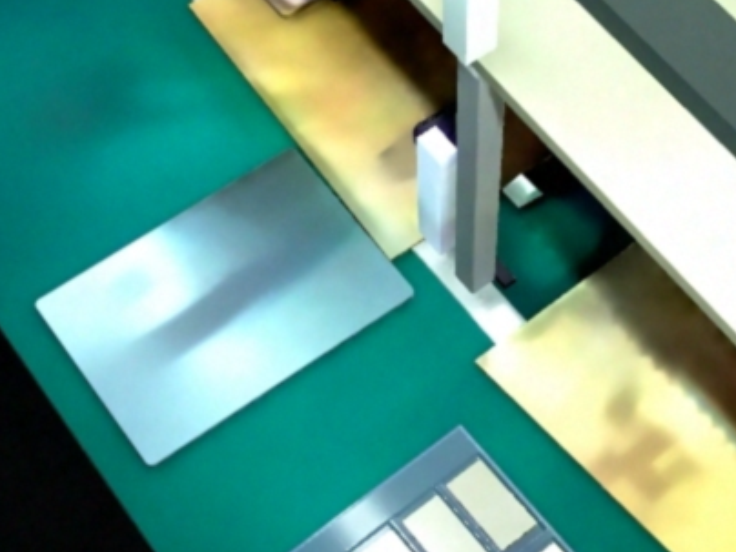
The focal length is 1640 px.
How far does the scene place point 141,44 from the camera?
2.292 m

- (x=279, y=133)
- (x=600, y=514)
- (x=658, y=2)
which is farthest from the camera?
(x=279, y=133)

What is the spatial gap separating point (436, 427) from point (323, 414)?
0.138 m

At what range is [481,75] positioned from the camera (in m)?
1.679

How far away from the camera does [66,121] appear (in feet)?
7.326

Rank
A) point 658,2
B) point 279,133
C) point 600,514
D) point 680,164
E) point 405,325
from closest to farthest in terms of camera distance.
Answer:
1. point 658,2
2. point 680,164
3. point 600,514
4. point 405,325
5. point 279,133

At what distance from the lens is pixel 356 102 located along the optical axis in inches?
87.44

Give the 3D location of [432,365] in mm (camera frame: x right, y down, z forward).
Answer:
(80, 110, 2035)

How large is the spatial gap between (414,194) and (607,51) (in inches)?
20.79

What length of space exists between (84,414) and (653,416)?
68.9cm

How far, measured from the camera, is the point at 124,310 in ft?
6.825

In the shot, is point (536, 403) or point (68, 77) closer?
point (536, 403)

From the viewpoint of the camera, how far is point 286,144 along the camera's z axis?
7.224ft

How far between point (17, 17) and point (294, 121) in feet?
1.439

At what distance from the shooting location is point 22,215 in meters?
2.162

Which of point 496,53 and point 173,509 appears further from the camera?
point 173,509

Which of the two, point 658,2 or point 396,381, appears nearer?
point 658,2

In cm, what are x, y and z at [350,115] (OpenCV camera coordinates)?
(-2.3, -21.6, 221.1)

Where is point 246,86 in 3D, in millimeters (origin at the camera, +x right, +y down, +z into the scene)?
(-166, -260, 2251)

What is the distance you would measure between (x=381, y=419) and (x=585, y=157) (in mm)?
529

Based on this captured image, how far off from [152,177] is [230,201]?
115 mm

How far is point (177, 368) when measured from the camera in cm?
203.8

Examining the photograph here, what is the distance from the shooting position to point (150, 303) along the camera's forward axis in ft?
6.837
